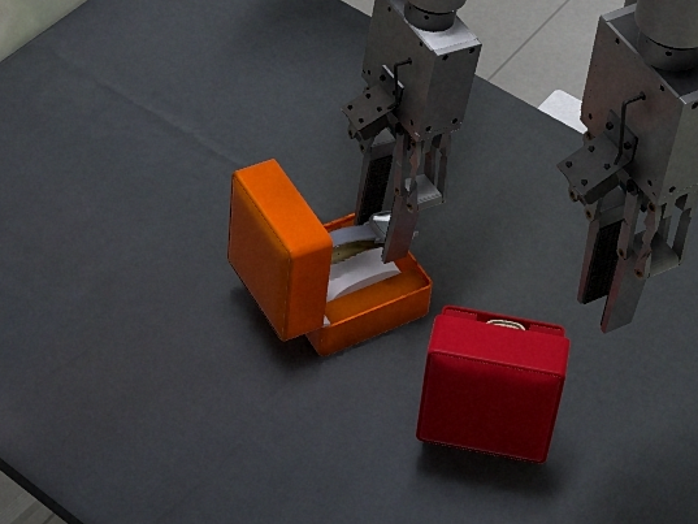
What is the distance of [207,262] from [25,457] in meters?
0.24

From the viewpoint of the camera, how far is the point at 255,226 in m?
1.29

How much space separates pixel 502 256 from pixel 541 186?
9.3cm

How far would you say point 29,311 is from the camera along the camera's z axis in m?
1.39

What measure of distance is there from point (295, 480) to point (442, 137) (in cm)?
28.2

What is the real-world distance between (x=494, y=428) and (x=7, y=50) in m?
0.63

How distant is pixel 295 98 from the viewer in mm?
1570

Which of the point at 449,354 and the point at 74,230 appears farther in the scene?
the point at 74,230

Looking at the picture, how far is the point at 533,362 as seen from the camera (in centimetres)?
120.0

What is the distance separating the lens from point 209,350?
1372 millimetres

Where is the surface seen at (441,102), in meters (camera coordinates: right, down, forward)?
(0.066, -0.115, 1.229)

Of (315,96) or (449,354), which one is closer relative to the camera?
(449,354)

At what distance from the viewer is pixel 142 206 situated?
147.2cm

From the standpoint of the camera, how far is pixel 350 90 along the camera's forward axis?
62.23 inches

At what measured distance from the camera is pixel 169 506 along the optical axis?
127.4cm

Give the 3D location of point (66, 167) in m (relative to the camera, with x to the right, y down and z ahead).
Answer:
(-0.247, -0.083, 1.498)

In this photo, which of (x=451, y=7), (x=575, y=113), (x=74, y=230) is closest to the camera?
(x=451, y=7)

